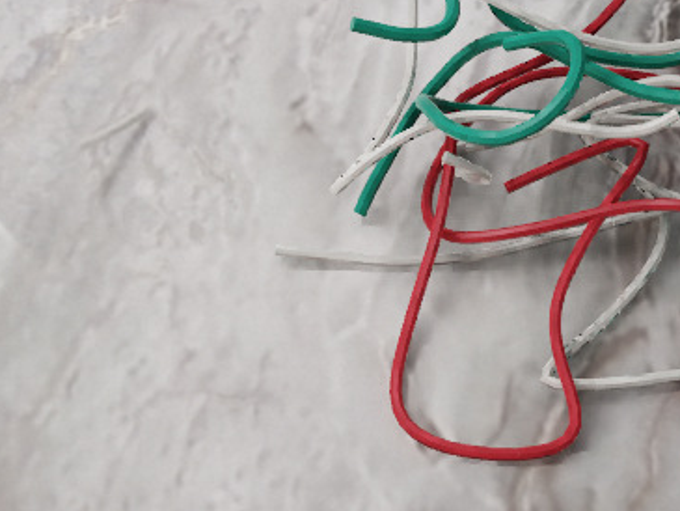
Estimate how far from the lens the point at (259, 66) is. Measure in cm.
The point at (259, 66) sits about 37.0cm away.
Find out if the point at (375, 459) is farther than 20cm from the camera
Yes
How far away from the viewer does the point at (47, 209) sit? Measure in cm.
Around 34.1cm.
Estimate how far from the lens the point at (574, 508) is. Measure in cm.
About 29.7cm.
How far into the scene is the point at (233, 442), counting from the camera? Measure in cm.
It's about 30.5cm away.
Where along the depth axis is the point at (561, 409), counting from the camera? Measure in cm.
31.1cm, roughly.
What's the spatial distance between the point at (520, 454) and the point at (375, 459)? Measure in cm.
2.7cm or so.
